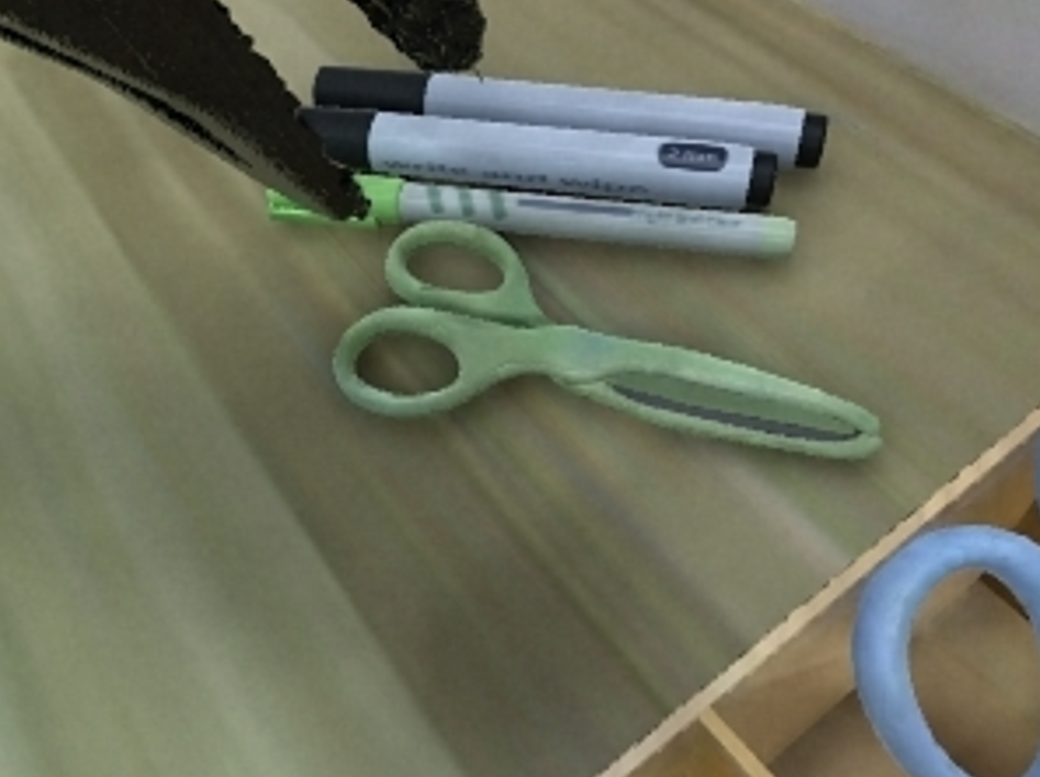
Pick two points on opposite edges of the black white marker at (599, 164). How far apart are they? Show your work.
True span ≈ 11.0 cm
Edges: (368, 143), (776, 180)
Span in the image = √((776 - 368)² + (180 - 143)²) = 410 px
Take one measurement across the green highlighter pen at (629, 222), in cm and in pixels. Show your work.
True span ≈ 10.3 cm
Edges: (399, 200), (794, 239)
Span in the image = √((794 - 399)² + (239 - 200)²) = 397 px
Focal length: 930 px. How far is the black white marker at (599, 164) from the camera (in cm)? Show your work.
Depth = focal length × true span / span in the image = 930 × 11.0 / 410 = 25.0 cm
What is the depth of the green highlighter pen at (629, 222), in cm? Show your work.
Depth = focal length × true span / span in the image = 930 × 10.3 / 397 = 24.1 cm
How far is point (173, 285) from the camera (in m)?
0.26
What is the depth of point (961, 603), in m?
0.18
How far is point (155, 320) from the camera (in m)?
0.26
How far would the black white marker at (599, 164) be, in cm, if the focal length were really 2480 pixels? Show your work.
Depth = focal length × true span / span in the image = 2480 × 11.0 / 410 = 66.5 cm
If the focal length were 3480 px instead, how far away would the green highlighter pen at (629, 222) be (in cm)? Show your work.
Depth = focal length × true span / span in the image = 3480 × 10.3 / 397 = 90.3 cm
